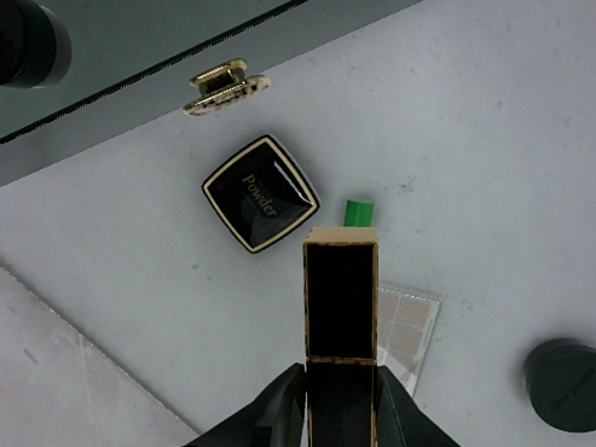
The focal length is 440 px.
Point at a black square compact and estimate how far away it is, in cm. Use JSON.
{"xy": [244, 192], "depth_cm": 30.3}
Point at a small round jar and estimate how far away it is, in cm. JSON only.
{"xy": [63, 38], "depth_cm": 22.5}
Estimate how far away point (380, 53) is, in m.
0.292
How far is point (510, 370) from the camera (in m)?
0.329
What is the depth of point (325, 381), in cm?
13.9
